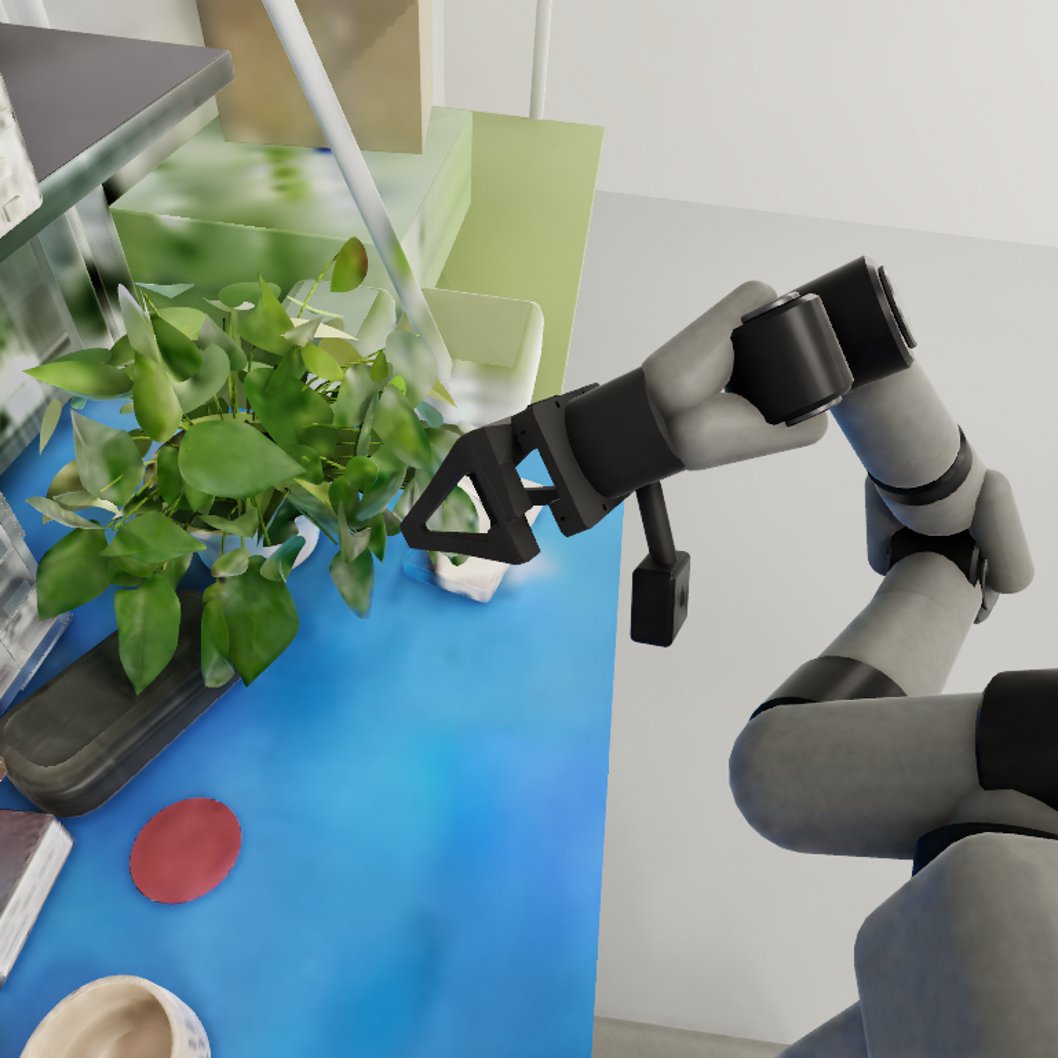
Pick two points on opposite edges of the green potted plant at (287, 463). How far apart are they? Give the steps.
Physical size ≈ 35.0 cm
Endpoints: (42, 514), (448, 430)
Apparent size = √((448 − 42)² + (514 − 430)²) = 415 px
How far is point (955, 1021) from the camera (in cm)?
27.2
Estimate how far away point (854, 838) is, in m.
0.393
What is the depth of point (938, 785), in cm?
35.9
